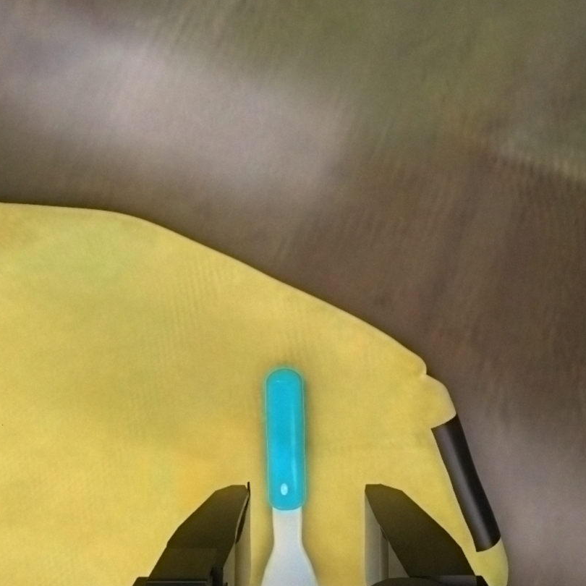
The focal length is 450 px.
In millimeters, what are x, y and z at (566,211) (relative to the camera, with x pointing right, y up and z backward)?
(113, 34, -184)

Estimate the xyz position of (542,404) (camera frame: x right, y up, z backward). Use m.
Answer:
(0.100, -0.044, -0.183)

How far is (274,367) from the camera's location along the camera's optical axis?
178mm

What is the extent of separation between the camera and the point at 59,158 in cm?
18.0

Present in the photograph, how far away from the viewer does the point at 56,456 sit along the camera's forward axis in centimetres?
17.7

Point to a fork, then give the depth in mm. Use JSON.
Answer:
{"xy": [287, 494], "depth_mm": 167}

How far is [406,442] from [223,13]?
18.6 centimetres

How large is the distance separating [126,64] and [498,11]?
0.157m

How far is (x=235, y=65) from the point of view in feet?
0.597

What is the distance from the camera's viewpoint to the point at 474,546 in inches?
6.58

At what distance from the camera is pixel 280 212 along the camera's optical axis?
182 millimetres

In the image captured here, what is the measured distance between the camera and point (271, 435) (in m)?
0.168

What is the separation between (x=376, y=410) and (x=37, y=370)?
130mm

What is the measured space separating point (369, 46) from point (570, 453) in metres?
0.184

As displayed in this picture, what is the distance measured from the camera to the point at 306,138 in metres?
0.182
